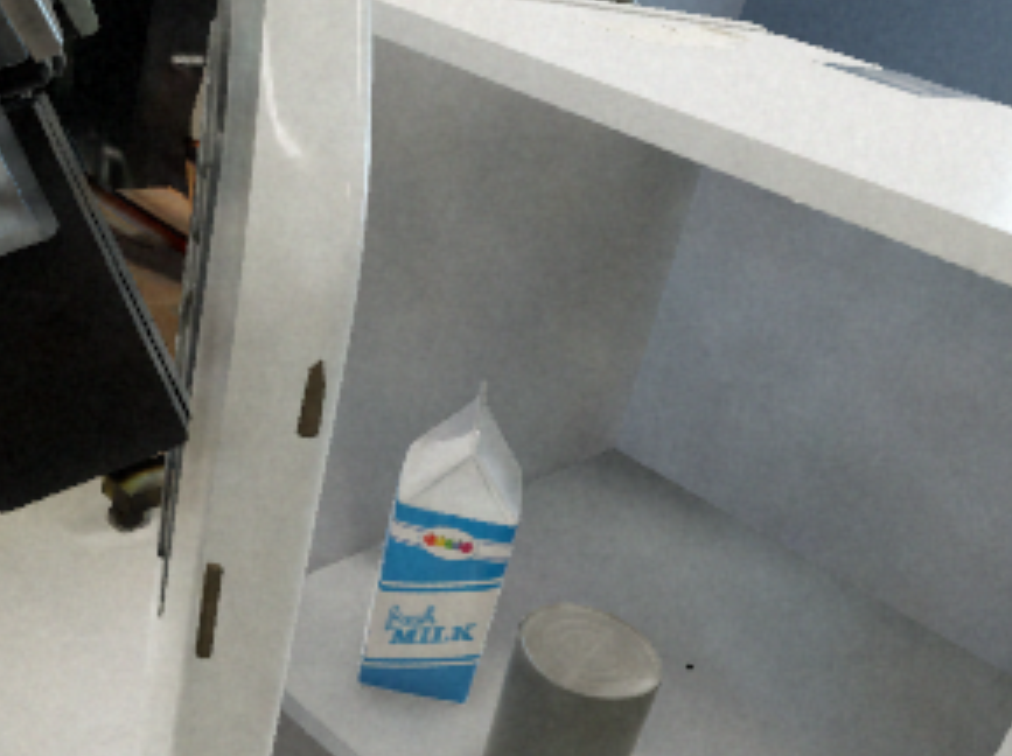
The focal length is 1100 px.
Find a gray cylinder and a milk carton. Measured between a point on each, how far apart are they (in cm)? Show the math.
Gray cylinder: pixel (607, 684), depth ≈ 31.0 cm
Milk carton: pixel (439, 484), depth ≈ 34.0 cm
Gap in the image plane ≈ 7.4 cm
Depth gap = 34.0 − 31.0 = 3.0 cm
Straight-line distance = √(gap in the image plane² + depth gap²) = √(7.4² + 3.0²) = 8.0 cm
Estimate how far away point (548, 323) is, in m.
0.480
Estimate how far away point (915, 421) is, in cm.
48.7
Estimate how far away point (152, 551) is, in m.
1.400
